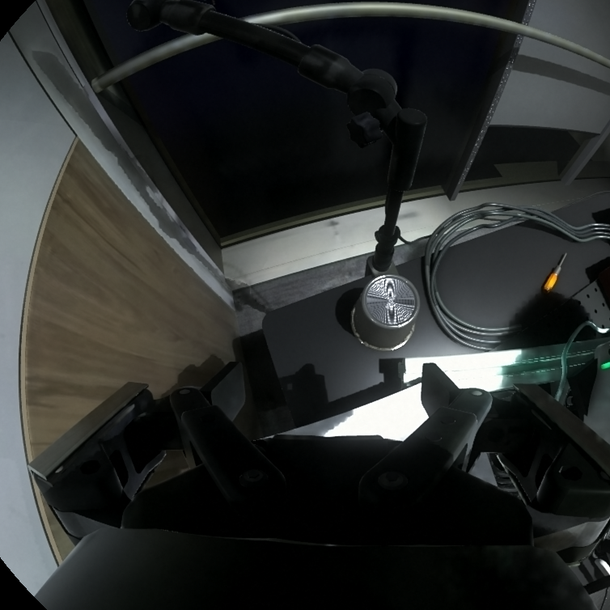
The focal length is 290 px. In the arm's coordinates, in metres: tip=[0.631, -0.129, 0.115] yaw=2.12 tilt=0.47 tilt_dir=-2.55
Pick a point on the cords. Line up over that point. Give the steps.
Cords: at (431, 238)
Going straight down, the gripper lands at: (339, 389)
Offset right in the image ≈ 0.115 m
Offset up in the image ≈ 0.178 m
Image right, in the arm's axes = (cos(yaw), sin(yaw)) = (cos(2.12), sin(2.12)) = (-0.522, 0.853)
Image up, in the arm's axes = (-sin(yaw), cos(yaw)) = (-0.853, -0.522)
Move = offset right × image right + offset up × image up = 0.115 × (-0.522, 0.853) + 0.178 × (-0.853, -0.522) = (-0.212, 0.005) m
Goal = tip + move = (0.631, -0.129) + (-0.212, 0.005) = (0.419, -0.124) m
Distance to move = √((-0.212)² + 0.005²) = 0.212 m
Already lined up (within 0.02 m)? 0.212 ≥ 0.02, so no
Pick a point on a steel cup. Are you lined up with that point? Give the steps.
Steel cup: at (386, 320)
Going straight down, the gripper lands at: (339, 389)
Offset right in the image ≈ 0.044 m
Offset up in the image ≈ 0.058 m
Image right, in the arm's axes = (cos(yaw), sin(yaw)) = (cos(2.12), sin(2.12)) = (-0.522, 0.853)
Image up, in the arm's axes = (-sin(yaw), cos(yaw)) = (-0.853, -0.522)
Move = offset right × image right + offset up × image up = 0.044 × (-0.522, 0.853) + 0.058 × (-0.853, -0.522) = (-0.072, 0.007) m
Goal = tip + move = (0.631, -0.129) + (-0.072, 0.007) = (0.559, -0.122) m
Distance to move = √((-0.072)² + 0.007²) = 0.072 m
Lined up (within 0.02 m)? 0.072 ≥ 0.02, so no
